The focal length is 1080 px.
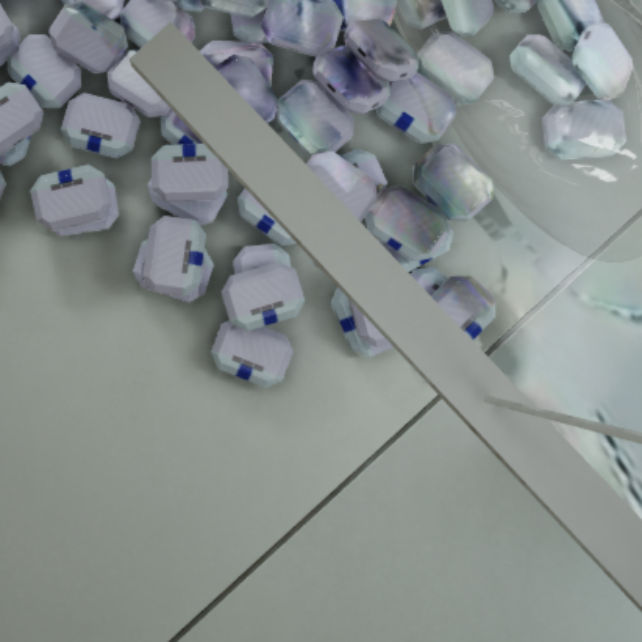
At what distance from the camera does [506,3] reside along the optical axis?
864 mm

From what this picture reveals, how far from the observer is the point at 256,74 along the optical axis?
0.820m

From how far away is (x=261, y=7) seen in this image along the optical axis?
823 millimetres

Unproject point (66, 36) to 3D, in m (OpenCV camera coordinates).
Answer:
(-0.196, -0.221, 0.808)

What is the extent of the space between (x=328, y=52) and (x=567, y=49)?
188 mm

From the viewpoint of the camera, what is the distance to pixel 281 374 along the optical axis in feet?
2.766

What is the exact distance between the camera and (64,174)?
0.804 m

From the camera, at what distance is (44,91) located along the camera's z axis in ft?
2.693

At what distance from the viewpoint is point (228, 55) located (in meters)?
0.836

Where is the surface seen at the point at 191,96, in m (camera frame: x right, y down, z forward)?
(-0.041, -0.072, 0.339)

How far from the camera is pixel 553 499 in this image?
351mm

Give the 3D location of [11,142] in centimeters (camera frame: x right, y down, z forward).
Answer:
(-23.7, -13.7, 80.3)

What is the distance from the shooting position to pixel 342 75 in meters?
0.814
